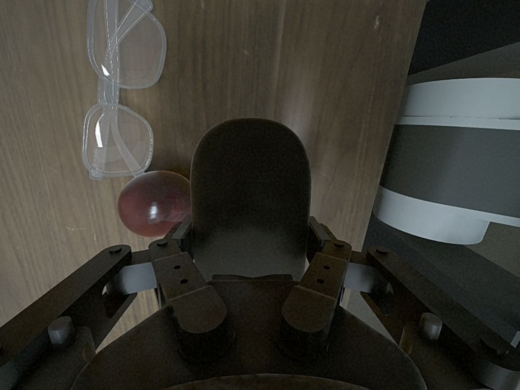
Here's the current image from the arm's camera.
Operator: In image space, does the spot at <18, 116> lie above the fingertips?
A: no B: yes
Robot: B
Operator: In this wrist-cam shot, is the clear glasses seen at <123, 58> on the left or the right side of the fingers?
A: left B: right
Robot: A
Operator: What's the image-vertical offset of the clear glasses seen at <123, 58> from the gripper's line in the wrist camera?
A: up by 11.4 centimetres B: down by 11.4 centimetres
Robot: A
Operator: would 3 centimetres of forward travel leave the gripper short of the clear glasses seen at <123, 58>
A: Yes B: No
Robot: A
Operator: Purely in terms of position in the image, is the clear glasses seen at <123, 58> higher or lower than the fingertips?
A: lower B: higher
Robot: B
